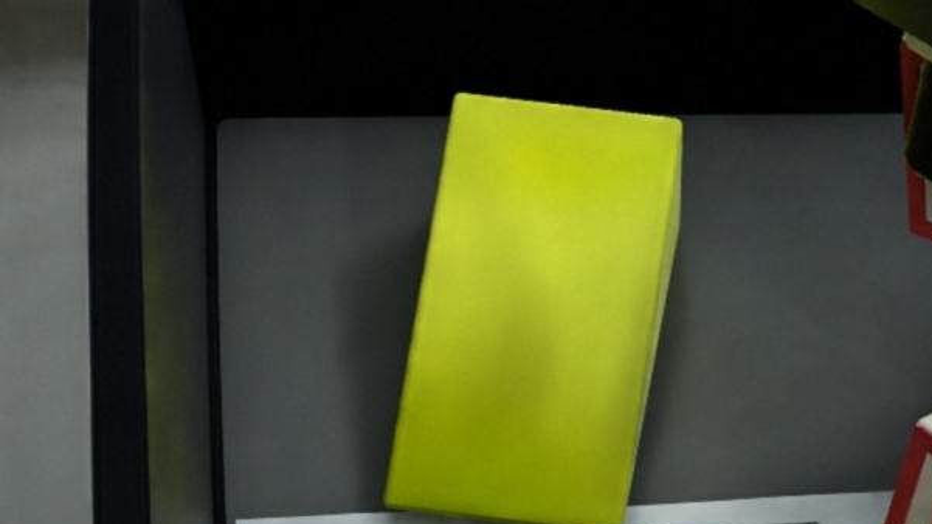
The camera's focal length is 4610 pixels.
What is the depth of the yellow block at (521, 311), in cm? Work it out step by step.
Actual size ≈ 3.1 cm
Endpoints: (418, 293), (658, 335)
Size in the image = √((658 - 418)² + (335 - 293)²) = 244 px
Depth = focal length · actual size / size in the image = 4610 · 3.1 / 244 = 58.6 cm
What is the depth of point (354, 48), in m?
0.63
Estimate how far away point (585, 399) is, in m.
0.57
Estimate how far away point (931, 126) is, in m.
0.56
